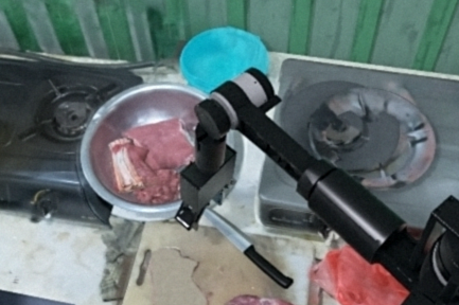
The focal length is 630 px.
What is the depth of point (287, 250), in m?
1.243
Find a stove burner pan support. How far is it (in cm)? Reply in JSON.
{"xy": [366, 103], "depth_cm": 129.9}
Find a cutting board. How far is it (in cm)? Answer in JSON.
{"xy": [188, 299], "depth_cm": 119.3}
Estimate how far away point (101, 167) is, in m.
1.346
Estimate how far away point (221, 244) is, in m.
1.256
